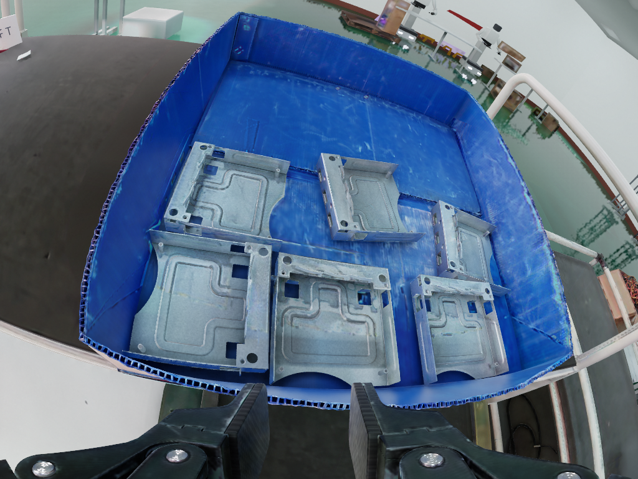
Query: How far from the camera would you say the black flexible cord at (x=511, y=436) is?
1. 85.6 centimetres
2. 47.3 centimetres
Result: 1
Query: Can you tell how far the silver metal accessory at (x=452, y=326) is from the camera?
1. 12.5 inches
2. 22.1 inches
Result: 1
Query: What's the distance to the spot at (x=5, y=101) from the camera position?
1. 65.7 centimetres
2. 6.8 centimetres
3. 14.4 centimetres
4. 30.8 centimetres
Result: 4
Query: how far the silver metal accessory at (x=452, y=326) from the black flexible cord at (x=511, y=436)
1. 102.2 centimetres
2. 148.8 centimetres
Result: 1
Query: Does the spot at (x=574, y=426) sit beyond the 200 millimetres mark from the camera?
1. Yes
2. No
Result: 1
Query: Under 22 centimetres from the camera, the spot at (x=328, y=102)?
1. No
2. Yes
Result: 1
